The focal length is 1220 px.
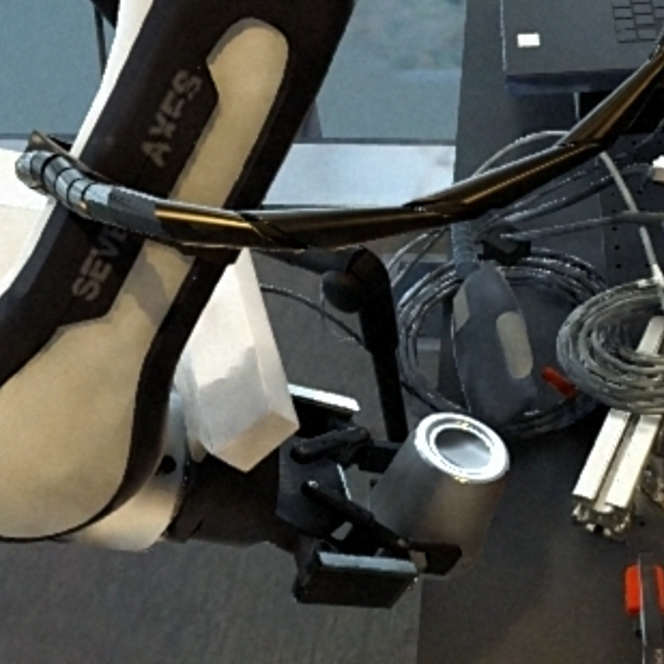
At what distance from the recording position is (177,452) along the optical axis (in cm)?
59.4

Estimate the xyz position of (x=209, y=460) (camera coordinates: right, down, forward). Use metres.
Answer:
(-0.059, 0.064, 0.609)

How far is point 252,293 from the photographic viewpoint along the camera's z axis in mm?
613

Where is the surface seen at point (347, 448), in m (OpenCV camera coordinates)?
(0.009, 0.067, 0.697)

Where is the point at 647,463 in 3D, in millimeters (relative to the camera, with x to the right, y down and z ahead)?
(227, 94, 852)

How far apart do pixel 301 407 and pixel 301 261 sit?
0.097 metres

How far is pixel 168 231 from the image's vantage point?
14.08 inches

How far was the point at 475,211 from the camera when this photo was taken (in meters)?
0.375

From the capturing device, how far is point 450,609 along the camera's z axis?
83.3 cm

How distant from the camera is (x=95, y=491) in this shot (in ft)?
1.508

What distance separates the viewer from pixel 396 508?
0.682 m

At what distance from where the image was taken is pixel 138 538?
1.972ft

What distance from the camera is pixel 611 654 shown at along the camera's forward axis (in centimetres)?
78.8
